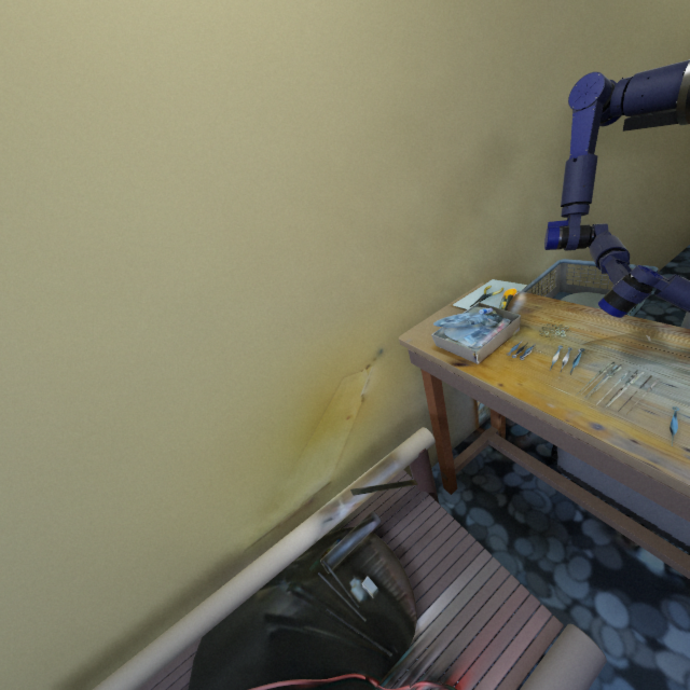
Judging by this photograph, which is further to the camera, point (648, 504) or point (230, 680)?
point (648, 504)

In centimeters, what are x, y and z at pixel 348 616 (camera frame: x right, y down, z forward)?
(1.0, 72.2, 85.1)

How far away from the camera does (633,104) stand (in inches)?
32.26

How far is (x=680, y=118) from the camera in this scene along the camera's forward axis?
0.755 meters

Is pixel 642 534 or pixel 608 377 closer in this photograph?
pixel 608 377

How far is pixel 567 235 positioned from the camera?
90.9 cm

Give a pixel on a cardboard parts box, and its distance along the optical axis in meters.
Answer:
[455,349], 0.899 meters

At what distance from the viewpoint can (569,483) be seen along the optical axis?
3.973ft

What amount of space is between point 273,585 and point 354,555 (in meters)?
0.262

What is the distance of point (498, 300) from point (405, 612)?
952 mm

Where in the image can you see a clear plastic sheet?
(647, 336)

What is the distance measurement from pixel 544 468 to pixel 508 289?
2.469 feet

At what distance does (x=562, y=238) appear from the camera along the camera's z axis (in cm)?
91.4

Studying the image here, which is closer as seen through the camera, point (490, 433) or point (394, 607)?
point (394, 607)

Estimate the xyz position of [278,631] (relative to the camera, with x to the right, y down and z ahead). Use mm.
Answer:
(-180, 778, 868)

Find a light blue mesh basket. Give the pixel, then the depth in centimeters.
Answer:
(561, 279), 151.9 centimeters

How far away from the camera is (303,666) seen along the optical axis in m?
0.791

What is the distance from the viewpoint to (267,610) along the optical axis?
919mm

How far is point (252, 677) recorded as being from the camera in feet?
2.655

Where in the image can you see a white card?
(498, 286)

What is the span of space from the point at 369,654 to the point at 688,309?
3.370 feet
